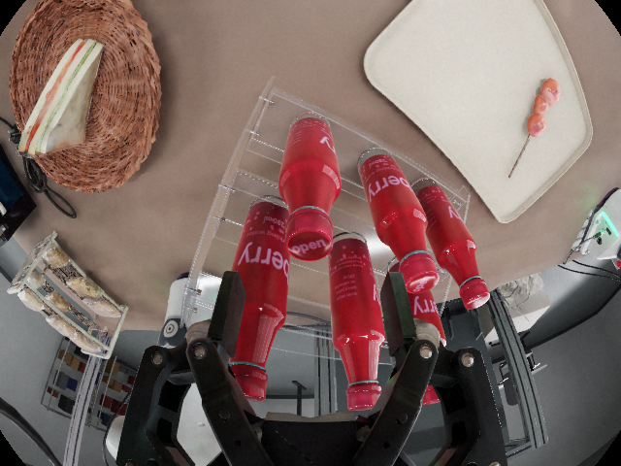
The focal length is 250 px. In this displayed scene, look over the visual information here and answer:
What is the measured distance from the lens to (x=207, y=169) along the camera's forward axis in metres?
0.318

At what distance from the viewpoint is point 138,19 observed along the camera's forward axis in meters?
0.138

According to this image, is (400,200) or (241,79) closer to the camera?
(400,200)

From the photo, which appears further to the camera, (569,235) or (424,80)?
(569,235)

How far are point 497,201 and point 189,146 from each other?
0.476 metres

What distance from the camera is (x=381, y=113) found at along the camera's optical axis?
26.7cm

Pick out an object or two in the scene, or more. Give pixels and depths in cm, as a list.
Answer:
- sandwich [55, 99]: 14.6 cm
- brown basket [114, 172]: 26.2 cm
- red bottle [355, 266]: 24.8 cm

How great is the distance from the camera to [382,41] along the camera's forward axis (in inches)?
8.04

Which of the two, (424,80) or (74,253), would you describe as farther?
(74,253)

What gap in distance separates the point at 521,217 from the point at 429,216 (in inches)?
11.19

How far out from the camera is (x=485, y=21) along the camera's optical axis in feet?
0.547

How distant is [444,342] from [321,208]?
0.200 meters

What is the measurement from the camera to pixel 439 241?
247 millimetres

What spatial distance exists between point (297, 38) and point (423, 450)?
113.9cm

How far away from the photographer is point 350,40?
210mm

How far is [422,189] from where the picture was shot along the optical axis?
0.304m

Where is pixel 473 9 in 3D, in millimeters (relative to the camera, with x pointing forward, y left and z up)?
(160, -181, 249)

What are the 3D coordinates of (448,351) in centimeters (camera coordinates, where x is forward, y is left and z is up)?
(8.6, -5.7, -4.9)
